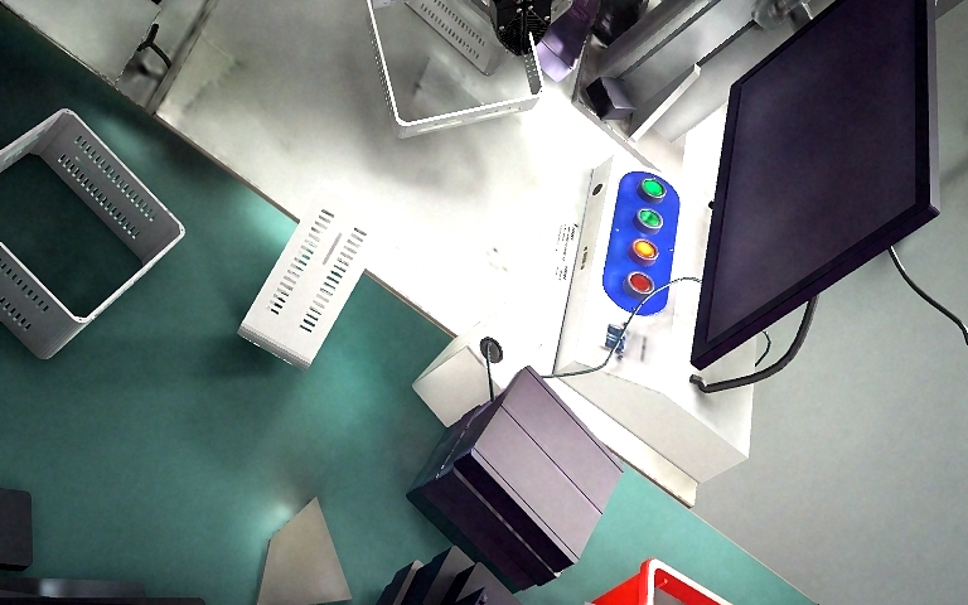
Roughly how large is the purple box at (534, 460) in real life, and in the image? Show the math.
True size ≈ 12.9 cm
Opposite edges: (487, 410), (595, 525)
Size in the image = √((595 - 487)² + (525 - 410)²) = 158 px
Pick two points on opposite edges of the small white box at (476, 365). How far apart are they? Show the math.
True size ≈ 11.4 cm
Opposite edges: (429, 407), (527, 322)
Size in the image = √((527 - 429)² + (407 - 322)²) = 130 px
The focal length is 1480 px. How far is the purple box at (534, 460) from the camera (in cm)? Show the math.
Depth = focal length · true size / size in the image = 1480 · 12.9 / 158 = 120.8 cm
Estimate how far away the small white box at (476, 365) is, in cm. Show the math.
Depth = focal length · true size / size in the image = 1480 · 11.4 / 130 = 129.8 cm
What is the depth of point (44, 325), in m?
1.02
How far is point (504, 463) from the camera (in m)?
1.17
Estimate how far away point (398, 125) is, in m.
1.33
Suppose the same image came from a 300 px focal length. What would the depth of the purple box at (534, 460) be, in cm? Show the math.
Depth = focal length · true size / size in the image = 300 · 12.9 / 158 = 24.5 cm
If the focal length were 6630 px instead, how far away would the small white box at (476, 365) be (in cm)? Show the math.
Depth = focal length · true size / size in the image = 6630 · 11.4 / 130 = 581.4 cm
